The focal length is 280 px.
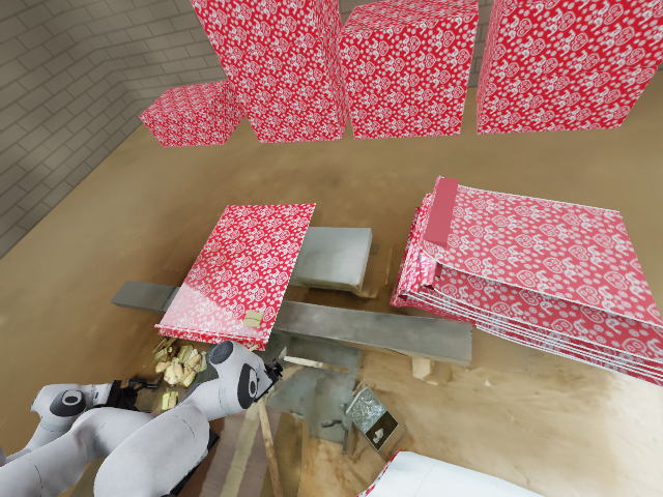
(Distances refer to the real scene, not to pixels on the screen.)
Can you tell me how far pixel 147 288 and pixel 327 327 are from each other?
3.364 feet

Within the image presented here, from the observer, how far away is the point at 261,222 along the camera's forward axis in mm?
1518

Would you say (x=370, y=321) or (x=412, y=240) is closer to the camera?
(x=370, y=321)

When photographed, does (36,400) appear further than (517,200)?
No

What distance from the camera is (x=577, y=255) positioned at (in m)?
0.893

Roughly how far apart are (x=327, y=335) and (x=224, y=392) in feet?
1.378

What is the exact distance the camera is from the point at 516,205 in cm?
109.2

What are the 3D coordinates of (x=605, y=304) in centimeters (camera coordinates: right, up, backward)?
(75.6, -15.6, -76.7)

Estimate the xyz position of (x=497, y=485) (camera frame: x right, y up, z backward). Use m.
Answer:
(0.451, -0.643, -0.755)

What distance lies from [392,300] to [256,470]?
2.507 feet

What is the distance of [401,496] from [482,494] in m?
0.235

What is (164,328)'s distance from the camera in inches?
48.43

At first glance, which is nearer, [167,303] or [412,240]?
[412,240]

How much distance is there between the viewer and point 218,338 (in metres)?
1.144

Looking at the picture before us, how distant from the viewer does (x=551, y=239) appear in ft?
3.120

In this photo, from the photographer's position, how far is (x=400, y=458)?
819 millimetres

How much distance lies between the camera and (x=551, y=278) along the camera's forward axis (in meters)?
0.849
